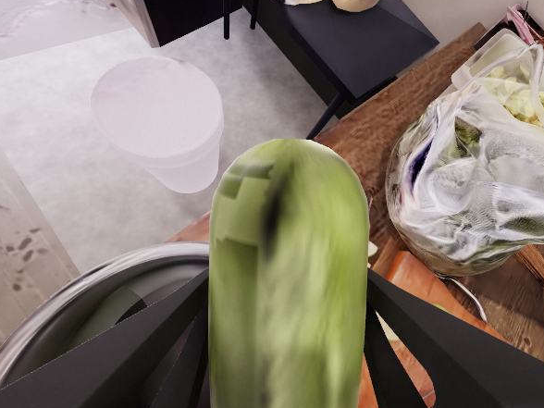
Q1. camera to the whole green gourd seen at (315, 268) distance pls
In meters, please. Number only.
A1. 0.063

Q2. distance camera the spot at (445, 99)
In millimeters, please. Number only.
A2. 302

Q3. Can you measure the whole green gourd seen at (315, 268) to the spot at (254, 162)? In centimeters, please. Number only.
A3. 3.6

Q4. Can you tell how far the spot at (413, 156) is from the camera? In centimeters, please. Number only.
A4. 29.8

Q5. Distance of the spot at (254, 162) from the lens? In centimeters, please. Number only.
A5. 6.9

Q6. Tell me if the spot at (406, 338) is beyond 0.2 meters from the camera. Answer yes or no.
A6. No.

